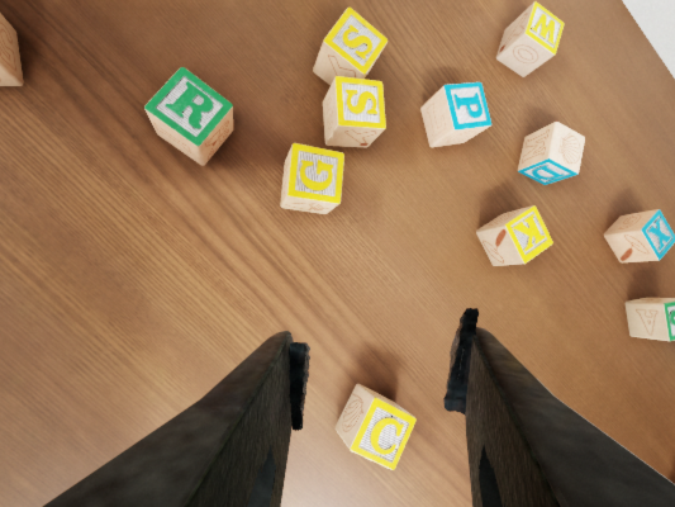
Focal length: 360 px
From the lens, pixel (365, 492) is about 216 mm away.
Between pixel (3, 160) and the wooden block at pixel (543, 151), the one that lies farther from the camera is the wooden block at pixel (543, 151).
The estimated depth of pixel (383, 506) from the camera is 218 mm.
